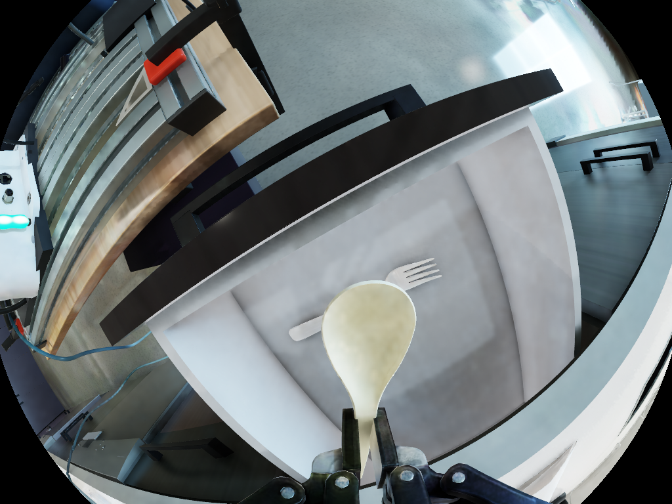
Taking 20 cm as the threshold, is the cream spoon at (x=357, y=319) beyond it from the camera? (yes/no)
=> No
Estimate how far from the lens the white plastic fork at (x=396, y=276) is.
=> 25.1 cm
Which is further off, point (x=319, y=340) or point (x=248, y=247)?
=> Point (x=319, y=340)
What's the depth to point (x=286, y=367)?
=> 27.1 cm
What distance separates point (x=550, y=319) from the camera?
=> 18.1 cm
